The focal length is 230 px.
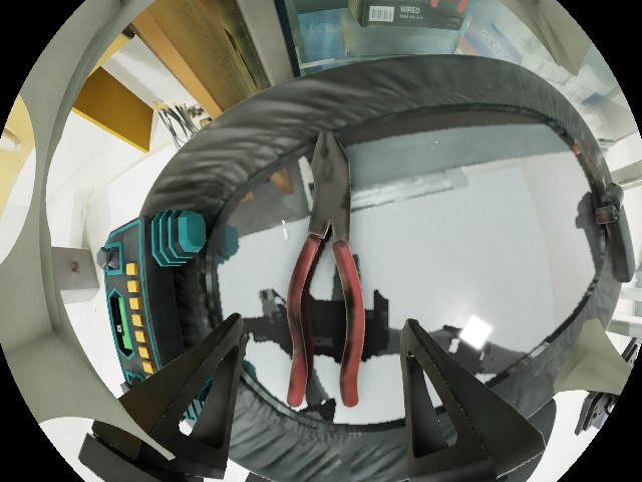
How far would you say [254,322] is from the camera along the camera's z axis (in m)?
0.165

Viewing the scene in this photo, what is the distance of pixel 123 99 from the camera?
1.605 ft

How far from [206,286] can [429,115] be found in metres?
0.235

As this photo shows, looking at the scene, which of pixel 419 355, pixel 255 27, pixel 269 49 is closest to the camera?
pixel 419 355

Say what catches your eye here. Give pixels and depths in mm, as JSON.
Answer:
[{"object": "red handled pliers", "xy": [325, 181], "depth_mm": 149}, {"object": "black teal electronic gadget", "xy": [139, 321], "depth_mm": 118}]

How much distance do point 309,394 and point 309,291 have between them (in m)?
0.086

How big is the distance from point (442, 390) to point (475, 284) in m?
0.133

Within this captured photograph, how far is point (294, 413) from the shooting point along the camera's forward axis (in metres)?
0.156

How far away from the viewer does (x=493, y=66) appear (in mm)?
161

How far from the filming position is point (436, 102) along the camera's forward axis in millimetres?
161

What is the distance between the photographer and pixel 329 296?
163 mm

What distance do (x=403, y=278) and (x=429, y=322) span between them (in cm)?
4.2

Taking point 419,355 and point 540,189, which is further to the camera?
point 540,189

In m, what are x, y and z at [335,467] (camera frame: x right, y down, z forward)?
(0.014, 0.210, 0.142)

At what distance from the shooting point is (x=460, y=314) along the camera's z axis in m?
0.154

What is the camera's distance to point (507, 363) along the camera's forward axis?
145 millimetres

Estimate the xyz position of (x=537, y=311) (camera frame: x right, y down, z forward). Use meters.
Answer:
(0.207, 0.068, 0.146)
